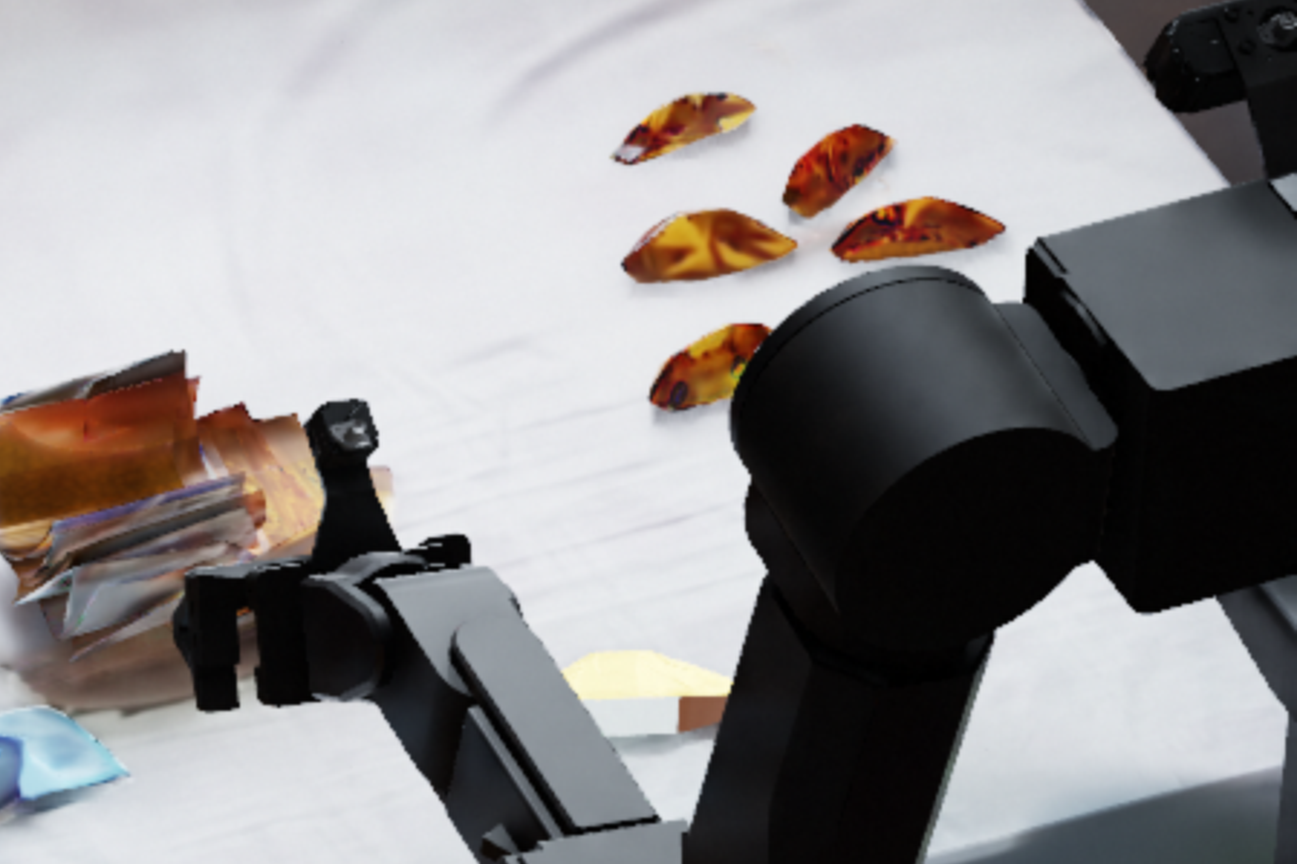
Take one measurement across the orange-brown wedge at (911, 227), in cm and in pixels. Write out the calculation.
True size ≈ 8.3 cm
Opposite edges: (838, 238), (990, 216)
Size in the image = sqrt((990 - 838)^2 + (238 - 216)^2) = 154 px
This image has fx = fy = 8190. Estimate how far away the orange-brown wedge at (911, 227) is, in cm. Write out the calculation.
Depth = focal length * true size / size in the image = 8190 * 8.3 / 154 = 441.4 cm
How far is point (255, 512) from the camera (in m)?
4.15
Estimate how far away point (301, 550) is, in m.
4.14
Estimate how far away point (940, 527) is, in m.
3.25
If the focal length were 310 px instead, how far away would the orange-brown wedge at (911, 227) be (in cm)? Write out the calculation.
Depth = focal length * true size / size in the image = 310 * 8.3 / 154 = 16.7 cm
